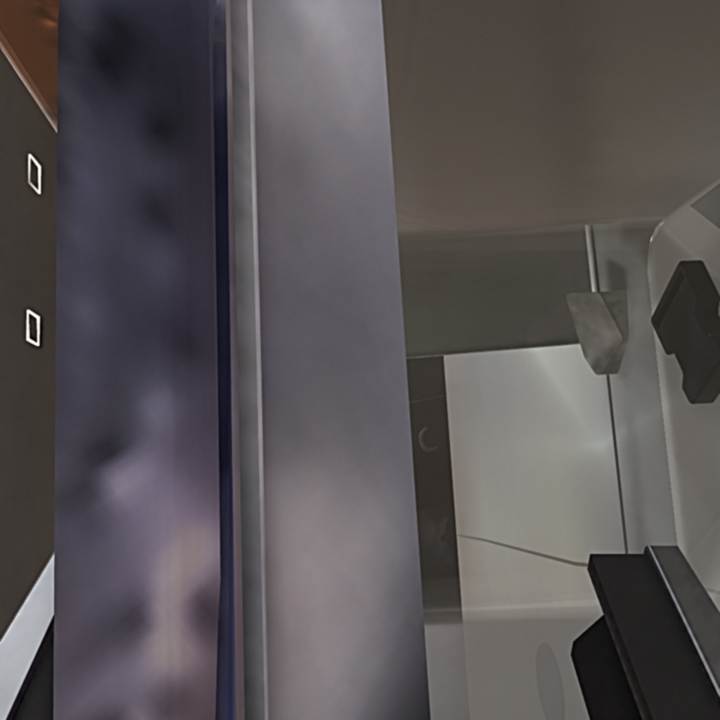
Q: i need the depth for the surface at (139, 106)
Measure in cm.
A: 8.4 cm.
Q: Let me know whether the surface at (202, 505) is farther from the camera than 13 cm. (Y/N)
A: N.
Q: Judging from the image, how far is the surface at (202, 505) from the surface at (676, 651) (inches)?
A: 2.2 in.
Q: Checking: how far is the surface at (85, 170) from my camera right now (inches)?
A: 3.1 in.
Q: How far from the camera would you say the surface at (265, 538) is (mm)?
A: 86 mm.
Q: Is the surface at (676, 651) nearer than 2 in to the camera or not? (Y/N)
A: N.
